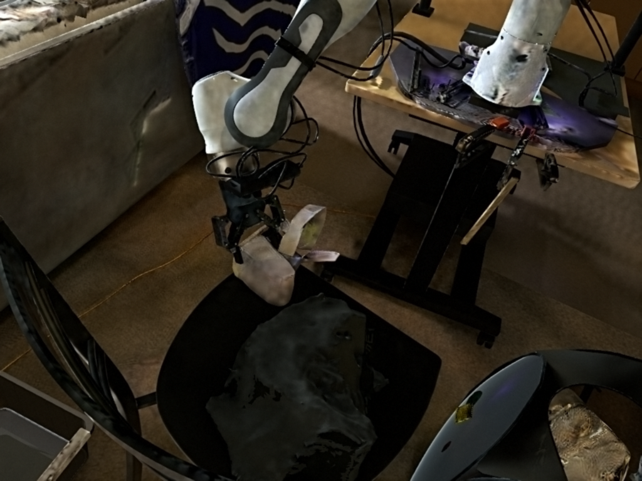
Camera distance of the headset located at (270, 277), in m? Roughly is fine. Reply in plain English. Answer: The camera is 0.9 meters from the headset located at (270, 277).
Camera distance of the spot at pixel (349, 232), in m? Roughly is fine. Reply in plain English. Answer: The camera is 1.9 meters from the spot at pixel (349, 232).
Camera distance of the dark clothing located at (308, 346), in m? Roughly is fine. Reply in plain English. Answer: The camera is 0.8 meters from the dark clothing located at (308, 346).
